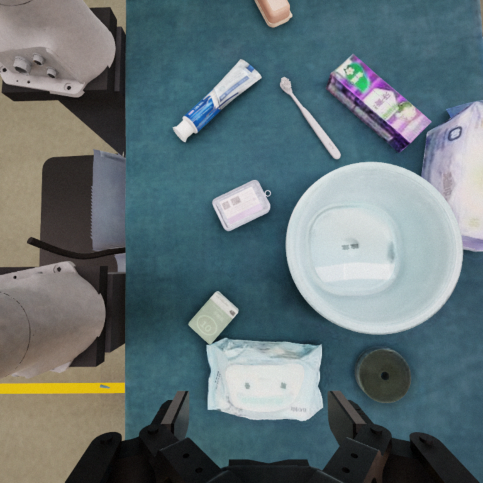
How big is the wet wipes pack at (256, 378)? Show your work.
True span ≈ 18.1 cm
Edge pixels: (208, 378), (319, 380)
Span in pixels = √((319 − 208)² + (380 − 378)²) = 111 px
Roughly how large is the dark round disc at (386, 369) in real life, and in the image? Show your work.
True span ≈ 8.6 cm
Edge pixels: (364, 392), (401, 355)
Span in pixels = √((401 − 364)² + (392 − 355)²) = 52 px
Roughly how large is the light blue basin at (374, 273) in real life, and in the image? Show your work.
True span ≈ 25.8 cm
Edge pixels: (311, 185), (437, 311)
Span in pixels = √((437 − 311)² + (311 − 185)²) = 178 px
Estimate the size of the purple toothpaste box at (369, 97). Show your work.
True span ≈ 18.4 cm
Edge pixels: (336, 68), (415, 137)
Span in pixels = √((415 − 336)² + (137 − 68)²) = 105 px
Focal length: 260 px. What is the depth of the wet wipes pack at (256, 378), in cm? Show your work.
Distance = focal length × true span ÷ span in pixels = 260 × 18.1 ÷ 111 = 42.4 cm
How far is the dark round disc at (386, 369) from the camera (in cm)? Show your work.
Distance = focal length × true span ÷ span in pixels = 260 × 8.6 ÷ 52 = 43.0 cm
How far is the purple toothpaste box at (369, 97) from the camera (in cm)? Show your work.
Distance = focal length × true span ÷ span in pixels = 260 × 18.4 ÷ 105 = 45.6 cm
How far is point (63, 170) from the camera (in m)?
1.09
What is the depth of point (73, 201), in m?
1.08
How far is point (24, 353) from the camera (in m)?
0.32
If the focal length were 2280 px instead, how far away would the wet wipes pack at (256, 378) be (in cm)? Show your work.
Distance = focal length × true span ÷ span in pixels = 2280 × 18.1 ÷ 111 = 371.8 cm
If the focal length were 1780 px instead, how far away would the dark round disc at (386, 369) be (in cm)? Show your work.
Distance = focal length × true span ÷ span in pixels = 1780 × 8.6 ÷ 52 = 294.4 cm
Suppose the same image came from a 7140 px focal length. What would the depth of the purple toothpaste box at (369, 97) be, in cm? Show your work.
Distance = focal length × true span ÷ span in pixels = 7140 × 18.4 ÷ 105 = 1251.2 cm
